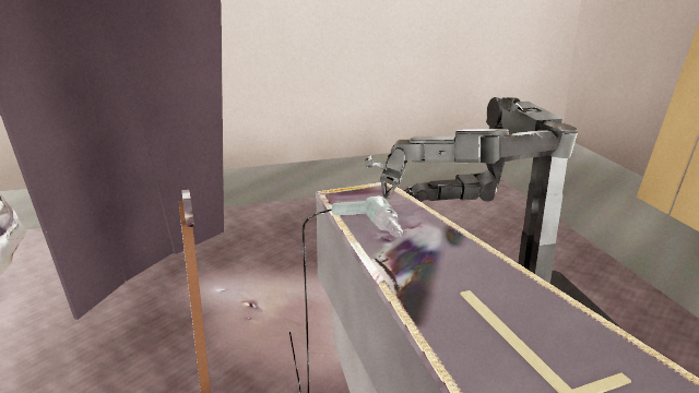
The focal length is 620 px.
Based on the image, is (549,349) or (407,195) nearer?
(549,349)

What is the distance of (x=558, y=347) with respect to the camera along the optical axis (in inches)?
55.74

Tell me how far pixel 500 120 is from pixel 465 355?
4.579 feet

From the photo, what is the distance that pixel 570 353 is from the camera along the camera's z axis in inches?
55.03

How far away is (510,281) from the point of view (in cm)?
168.2

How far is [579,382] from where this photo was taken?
51.46 inches

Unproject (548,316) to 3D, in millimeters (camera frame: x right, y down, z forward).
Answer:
(492, 295, 1531)

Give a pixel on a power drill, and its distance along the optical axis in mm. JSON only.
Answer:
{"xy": [382, 217], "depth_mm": 1923}

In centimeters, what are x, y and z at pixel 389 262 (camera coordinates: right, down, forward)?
(11.4, 18.9, 177.3)

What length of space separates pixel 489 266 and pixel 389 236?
331 mm

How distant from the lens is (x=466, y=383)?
1303mm

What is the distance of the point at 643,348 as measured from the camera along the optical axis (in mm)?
1411

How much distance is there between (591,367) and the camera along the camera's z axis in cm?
135.3

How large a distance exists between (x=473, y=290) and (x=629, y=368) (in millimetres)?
421

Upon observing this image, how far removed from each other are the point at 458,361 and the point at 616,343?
1.256 feet

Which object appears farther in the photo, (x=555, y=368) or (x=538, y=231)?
(x=538, y=231)

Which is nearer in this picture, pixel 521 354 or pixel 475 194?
pixel 521 354

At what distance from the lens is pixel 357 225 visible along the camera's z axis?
1.993 meters
